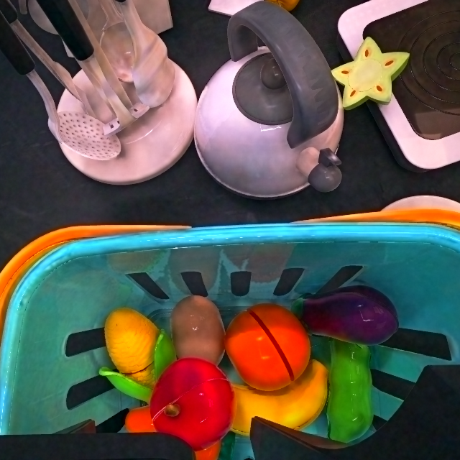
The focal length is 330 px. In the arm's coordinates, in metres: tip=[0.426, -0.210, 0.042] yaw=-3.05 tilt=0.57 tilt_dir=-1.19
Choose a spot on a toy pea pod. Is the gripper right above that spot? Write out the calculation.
Toy pea pod: at (348, 402)
Going straight down, the gripper lands at: (189, 393)
Gap right in the image: about 0.102 m
Gap up in the image: about -0.013 m
Image right, in the arm's axes = (cos(yaw), sin(yaw)) = (cos(-3.05), sin(-3.05)) = (-0.996, -0.091)
Image up, in the arm's axes = (-sin(yaw), cos(yaw)) = (0.091, -0.996)
Move = gap right * image right + gap up * image up = 0.102 * (-0.996, -0.091) + (-0.013) * (0.091, -0.996) = (-0.103, 0.004) m
New position = tip + move = (0.426, -0.210) + (-0.103, 0.004) = (0.323, -0.206) m
Length of the move = sqrt((-0.103)^2 + 0.004^2) = 0.103 m
Lined up (within 0.02 m)? 0.103 >= 0.02, so no
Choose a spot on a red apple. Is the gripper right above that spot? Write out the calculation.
Red apple: at (212, 398)
Going straight down, the gripper lands at: (189, 393)
Gap right in the image: about 0.014 m
Gap up in the image: about -0.002 m
Image right, in the arm's axes = (cos(yaw), sin(yaw)) = (cos(-3.05), sin(-3.05)) = (-0.996, -0.091)
Image up, in the arm's axes = (-sin(yaw), cos(yaw)) = (0.091, -0.996)
Move = gap right * image right + gap up * image up = 0.014 * (-0.996, -0.091) + (-0.002) * (0.091, -0.996) = (-0.014, 0.001) m
New position = tip + move = (0.426, -0.210) + (-0.014, 0.001) = (0.412, -0.209) m
Length of the move = sqrt((-0.014)^2 + 0.001^2) = 0.014 m
Lined up (within 0.02 m)? 0.014 < 0.02, so yes
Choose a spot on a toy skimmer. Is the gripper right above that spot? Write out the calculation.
Toy skimmer: at (90, 141)
Going straight down, the gripper lands at: (189, 393)
Gap right in the image: about -0.089 m
Gap up in the image: about 0.185 m
Image right, in the arm's axes = (cos(yaw), sin(yaw)) = (cos(-3.05), sin(-3.05)) = (-0.996, -0.091)
Image up, in the arm's axes = (-sin(yaw), cos(yaw)) = (0.091, -0.996)
Move = gap right * image right + gap up * image up = -0.089 * (-0.996, -0.091) + 0.185 * (0.091, -0.996) = (0.105, -0.176) m
New position = tip + move = (0.426, -0.210) + (0.105, -0.176) = (0.531, -0.386) m
Length of the move = sqrt(0.105^2 + (-0.176)^2) = 0.205 m
Lined up (within 0.02 m)? 0.205 >= 0.02, so no
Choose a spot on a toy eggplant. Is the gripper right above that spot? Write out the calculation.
Toy eggplant: at (370, 321)
Going straight down, the gripper lands at: (189, 393)
Gap right in the image: about 0.106 m
Gap up in the image: about 0.041 m
Image right, in the arm's axes = (cos(yaw), sin(yaw)) = (cos(-3.05), sin(-3.05)) = (-0.996, -0.091)
Image up, in the arm's axes = (-sin(yaw), cos(yaw)) = (0.091, -0.996)
Move = gap right * image right + gap up * image up = 0.106 * (-0.996, -0.091) + 0.041 * (0.091, -0.996) = (-0.102, -0.050) m
New position = tip + move = (0.426, -0.210) + (-0.102, -0.050) = (0.324, -0.260) m
Length of the move = sqrt((-0.102)^2 + (-0.050)^2) = 0.114 m
Lined up (within 0.02 m)? 0.114 >= 0.02, so no
